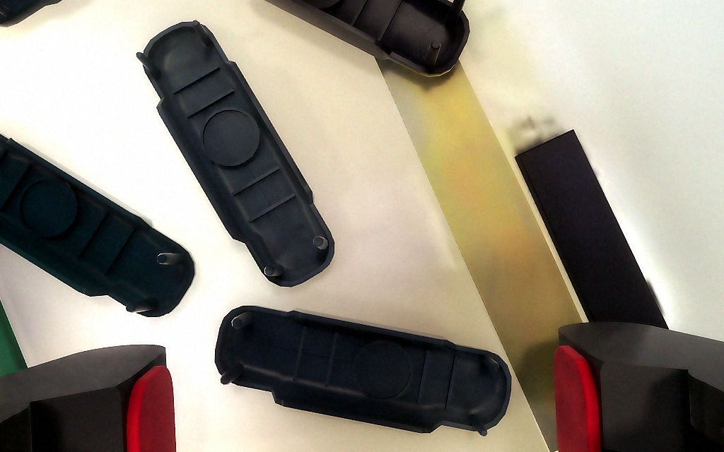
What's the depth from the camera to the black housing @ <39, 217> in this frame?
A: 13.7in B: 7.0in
B
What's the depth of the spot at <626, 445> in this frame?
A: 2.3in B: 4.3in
B
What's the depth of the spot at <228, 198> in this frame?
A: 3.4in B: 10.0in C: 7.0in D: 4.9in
C
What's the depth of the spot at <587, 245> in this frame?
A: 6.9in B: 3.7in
A
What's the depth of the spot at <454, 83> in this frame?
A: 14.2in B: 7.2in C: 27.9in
B
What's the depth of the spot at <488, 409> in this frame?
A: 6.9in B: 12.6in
A
